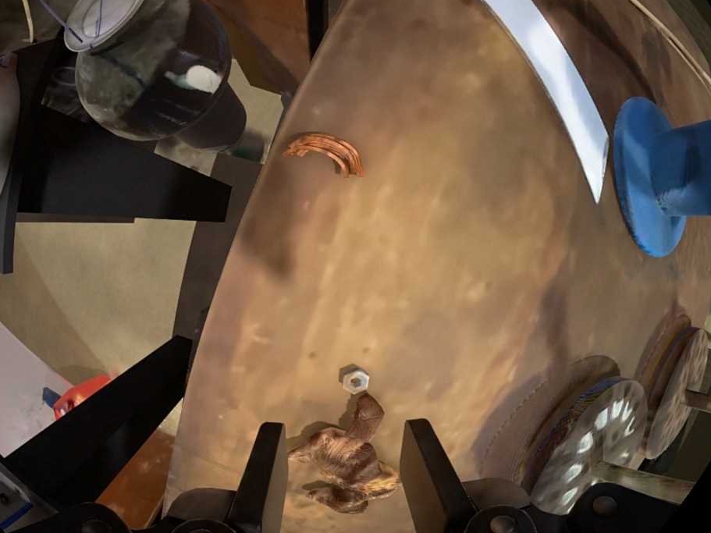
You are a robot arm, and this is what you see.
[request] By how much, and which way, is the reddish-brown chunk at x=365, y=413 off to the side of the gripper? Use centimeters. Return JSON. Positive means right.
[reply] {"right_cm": 1.5}
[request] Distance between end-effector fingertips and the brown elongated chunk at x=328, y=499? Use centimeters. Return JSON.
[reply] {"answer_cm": 13.0}
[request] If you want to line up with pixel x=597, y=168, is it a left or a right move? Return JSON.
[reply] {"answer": "right"}
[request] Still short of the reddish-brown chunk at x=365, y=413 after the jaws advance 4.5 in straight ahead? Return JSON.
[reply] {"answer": false}
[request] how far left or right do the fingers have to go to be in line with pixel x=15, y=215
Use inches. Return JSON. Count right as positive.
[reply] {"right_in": -10.3}
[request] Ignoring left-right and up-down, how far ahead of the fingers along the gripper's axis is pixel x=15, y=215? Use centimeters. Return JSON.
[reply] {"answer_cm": 8.1}
